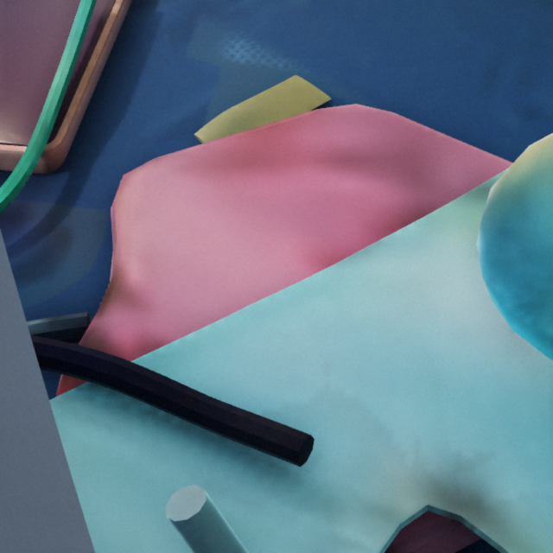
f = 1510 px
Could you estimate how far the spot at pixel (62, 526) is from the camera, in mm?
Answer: approx. 184 millimeters
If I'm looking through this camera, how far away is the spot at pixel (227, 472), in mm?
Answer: approx. 329 millimeters
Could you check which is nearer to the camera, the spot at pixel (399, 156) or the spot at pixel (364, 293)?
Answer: the spot at pixel (364, 293)
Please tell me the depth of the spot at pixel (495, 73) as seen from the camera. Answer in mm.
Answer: approx. 480 millimeters
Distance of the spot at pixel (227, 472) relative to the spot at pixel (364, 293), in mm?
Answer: approx. 63 millimeters
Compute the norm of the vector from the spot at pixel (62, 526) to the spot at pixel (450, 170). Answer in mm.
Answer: approx. 261 millimeters
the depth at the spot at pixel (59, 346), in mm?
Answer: approx. 346 millimeters
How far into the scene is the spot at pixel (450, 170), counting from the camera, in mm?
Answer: approx. 427 millimeters
